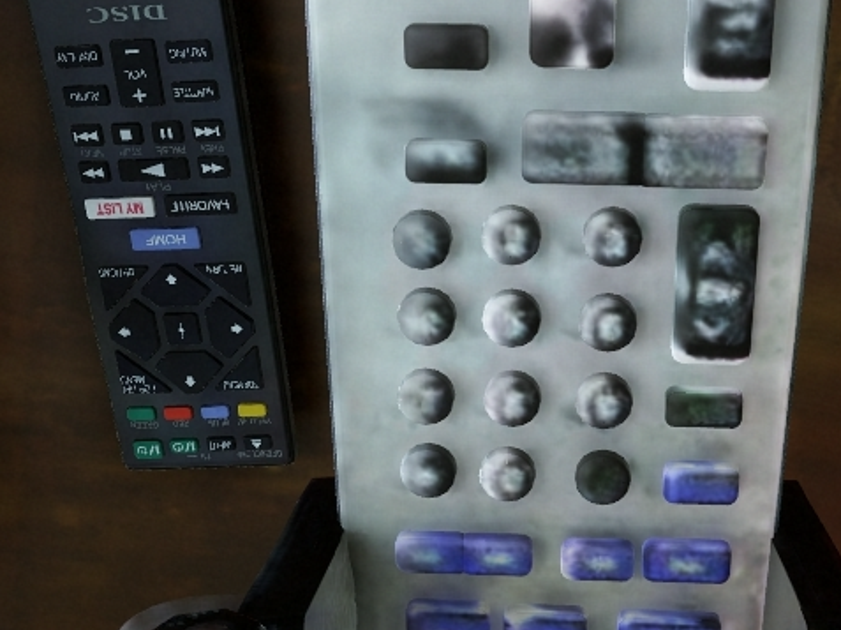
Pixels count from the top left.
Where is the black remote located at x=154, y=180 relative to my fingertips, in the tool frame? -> Move 9.4 cm left, 2.9 cm up and 13.3 cm forward.
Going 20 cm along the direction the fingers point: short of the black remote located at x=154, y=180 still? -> No.
